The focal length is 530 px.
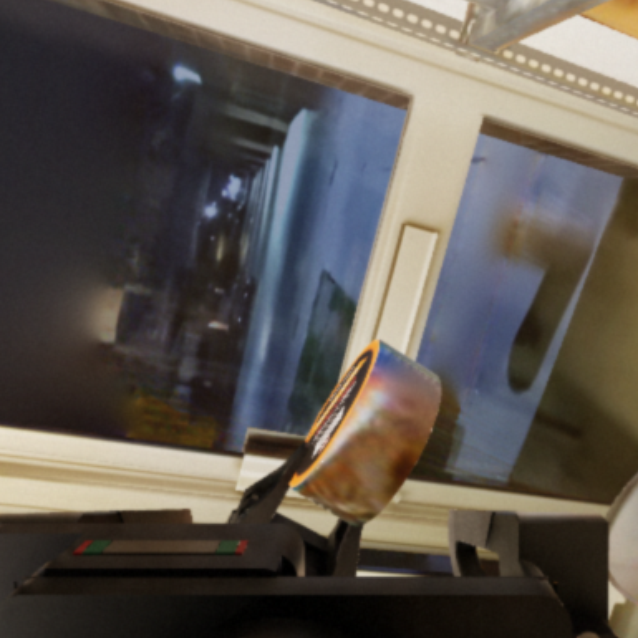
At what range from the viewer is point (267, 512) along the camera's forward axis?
0.381 meters

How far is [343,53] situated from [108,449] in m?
0.838

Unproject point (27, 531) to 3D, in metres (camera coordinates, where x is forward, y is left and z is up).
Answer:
(0.120, 0.062, -0.045)

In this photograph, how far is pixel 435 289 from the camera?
3.412 feet

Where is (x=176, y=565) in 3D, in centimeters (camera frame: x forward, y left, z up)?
(10.3, 2.6, -4.6)

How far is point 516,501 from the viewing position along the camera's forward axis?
1193 mm

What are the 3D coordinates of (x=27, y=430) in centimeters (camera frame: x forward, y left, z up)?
(100.3, 52.1, -19.9)

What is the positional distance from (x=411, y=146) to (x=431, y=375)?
698 millimetres

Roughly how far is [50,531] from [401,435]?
0.782ft

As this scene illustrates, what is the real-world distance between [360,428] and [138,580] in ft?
0.769

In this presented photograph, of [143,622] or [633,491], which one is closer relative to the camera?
[143,622]

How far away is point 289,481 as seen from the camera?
0.387 meters

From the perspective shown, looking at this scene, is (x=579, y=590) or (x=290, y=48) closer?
(x=579, y=590)

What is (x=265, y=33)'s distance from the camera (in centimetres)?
88.6

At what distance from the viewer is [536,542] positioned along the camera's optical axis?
0.117 meters

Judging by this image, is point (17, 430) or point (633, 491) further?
point (17, 430)

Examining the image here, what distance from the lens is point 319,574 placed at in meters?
0.402

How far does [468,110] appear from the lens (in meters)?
0.960

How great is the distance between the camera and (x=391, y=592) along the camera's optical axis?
94 millimetres

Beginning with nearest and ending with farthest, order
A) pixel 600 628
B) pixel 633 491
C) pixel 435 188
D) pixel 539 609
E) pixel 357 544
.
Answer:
pixel 539 609 → pixel 600 628 → pixel 357 544 → pixel 633 491 → pixel 435 188

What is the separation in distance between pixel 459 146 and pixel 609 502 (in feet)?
3.035

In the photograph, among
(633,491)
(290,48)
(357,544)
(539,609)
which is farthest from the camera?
(290,48)

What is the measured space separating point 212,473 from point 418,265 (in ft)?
1.880
